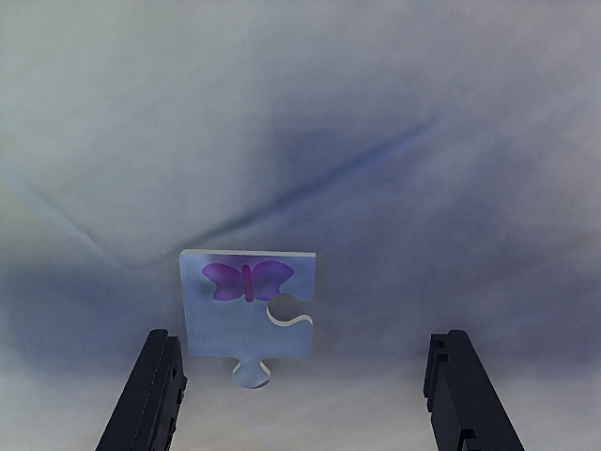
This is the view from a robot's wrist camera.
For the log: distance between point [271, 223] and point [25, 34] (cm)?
Just about 5.7 cm.
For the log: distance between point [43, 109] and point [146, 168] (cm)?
Just about 2.2 cm.
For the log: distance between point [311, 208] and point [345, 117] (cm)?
Just about 2.1 cm.
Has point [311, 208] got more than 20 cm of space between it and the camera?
no
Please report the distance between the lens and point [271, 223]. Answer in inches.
4.6 in or so.
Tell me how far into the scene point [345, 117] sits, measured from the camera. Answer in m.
The depth is 0.105 m.
